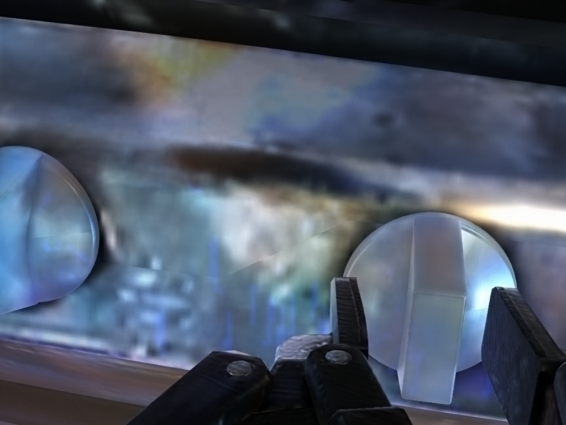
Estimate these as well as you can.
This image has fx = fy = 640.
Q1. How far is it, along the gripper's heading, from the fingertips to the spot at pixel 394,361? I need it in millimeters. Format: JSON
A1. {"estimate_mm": 16}

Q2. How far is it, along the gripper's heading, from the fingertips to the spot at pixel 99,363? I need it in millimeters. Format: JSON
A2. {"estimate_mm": 66}

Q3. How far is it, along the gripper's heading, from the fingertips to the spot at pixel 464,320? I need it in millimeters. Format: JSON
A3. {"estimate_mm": 10}

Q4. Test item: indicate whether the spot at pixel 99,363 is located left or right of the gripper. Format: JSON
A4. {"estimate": "left"}

